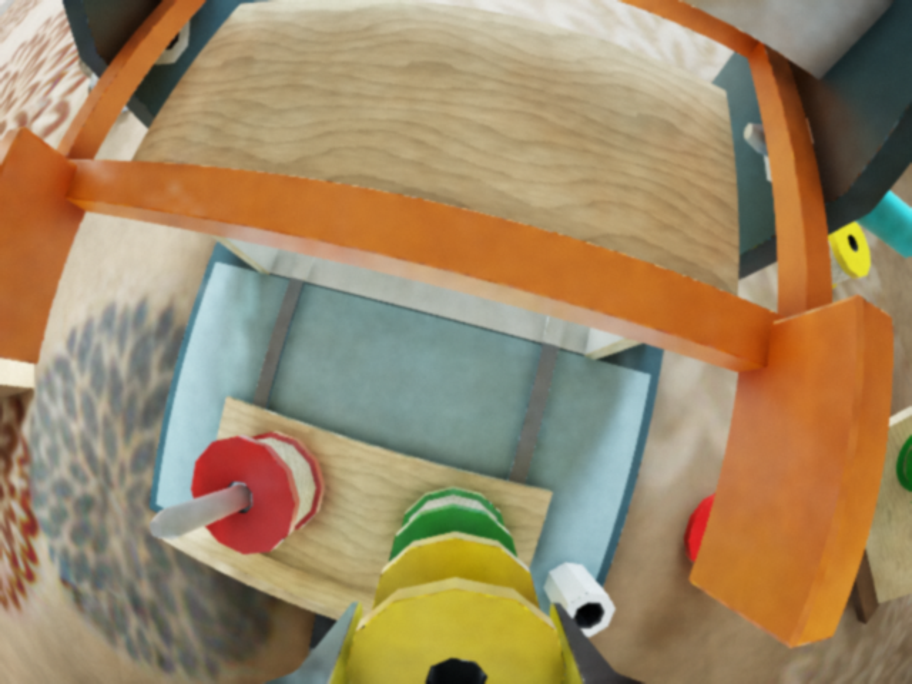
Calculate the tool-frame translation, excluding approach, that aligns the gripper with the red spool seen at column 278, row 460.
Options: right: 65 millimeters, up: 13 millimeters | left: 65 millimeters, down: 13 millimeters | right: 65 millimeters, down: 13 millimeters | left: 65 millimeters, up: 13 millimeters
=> left: 65 millimeters, up: 13 millimeters
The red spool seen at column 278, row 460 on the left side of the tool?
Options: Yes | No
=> Yes
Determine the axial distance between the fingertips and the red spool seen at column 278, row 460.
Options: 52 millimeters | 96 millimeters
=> 52 millimeters
